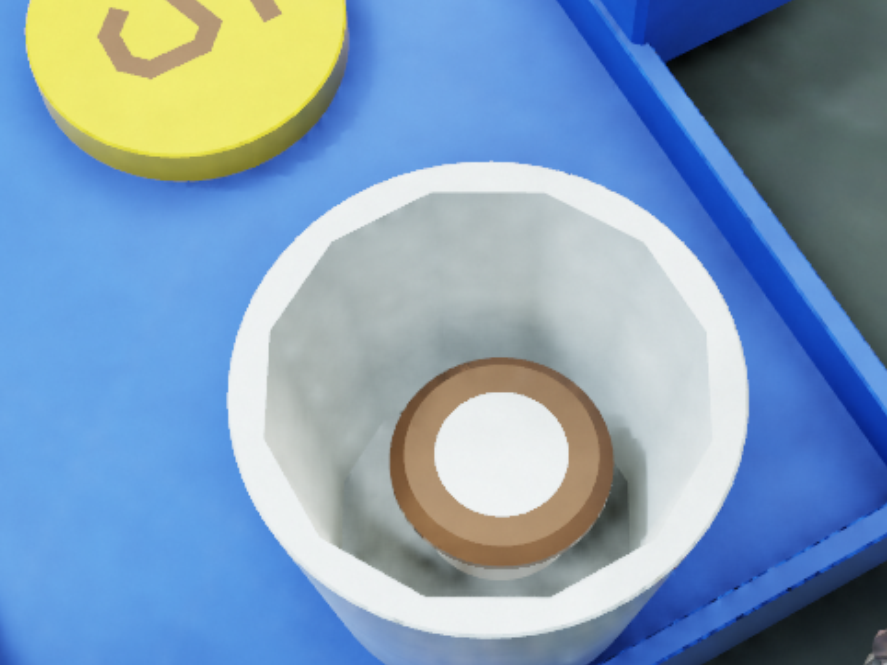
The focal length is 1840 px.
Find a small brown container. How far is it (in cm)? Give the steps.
Location: (473, 478)
Edges: (423, 385), (579, 541)
Size in pixels = sqrt((579 - 423)^2 + (541 - 385)^2) = 221 px
Physical size: about 2.2 cm
Depth = focal length * physical size / size in pixels = 1840 * 2.2 / 221 = 18.3 cm
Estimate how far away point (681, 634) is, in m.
0.183
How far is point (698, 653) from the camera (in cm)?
18.7
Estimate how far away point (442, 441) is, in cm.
18.0
